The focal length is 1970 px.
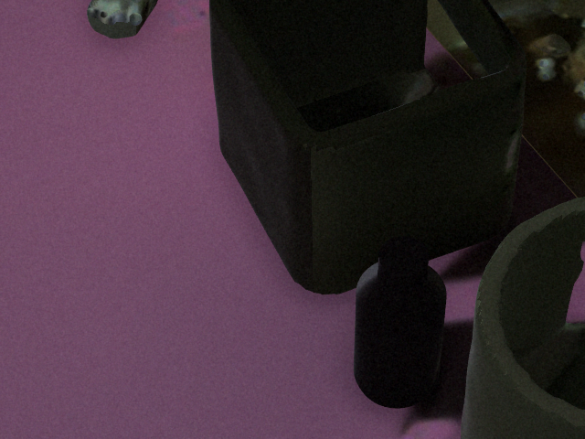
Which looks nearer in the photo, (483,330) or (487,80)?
(483,330)

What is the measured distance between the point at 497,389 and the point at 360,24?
0.536 feet

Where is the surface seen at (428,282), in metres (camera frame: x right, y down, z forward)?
(0.039, 0.018, 0.559)

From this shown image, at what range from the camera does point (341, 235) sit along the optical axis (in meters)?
0.589

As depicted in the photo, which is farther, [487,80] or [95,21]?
[95,21]

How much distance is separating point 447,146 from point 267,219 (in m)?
0.070

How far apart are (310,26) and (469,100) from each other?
0.259ft

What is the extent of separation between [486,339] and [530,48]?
0.606ft

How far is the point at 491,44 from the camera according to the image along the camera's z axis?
586 mm

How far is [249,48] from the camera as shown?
579 millimetres

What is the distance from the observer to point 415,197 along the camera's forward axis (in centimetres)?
59.0

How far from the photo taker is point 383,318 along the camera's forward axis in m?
0.556

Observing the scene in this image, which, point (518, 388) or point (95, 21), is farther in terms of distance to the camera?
point (95, 21)

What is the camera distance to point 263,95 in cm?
57.1

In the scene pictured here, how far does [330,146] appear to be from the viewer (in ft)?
1.827

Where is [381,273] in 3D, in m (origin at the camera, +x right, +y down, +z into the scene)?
(0.025, 0.015, 0.550)

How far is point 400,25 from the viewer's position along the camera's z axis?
2.116ft
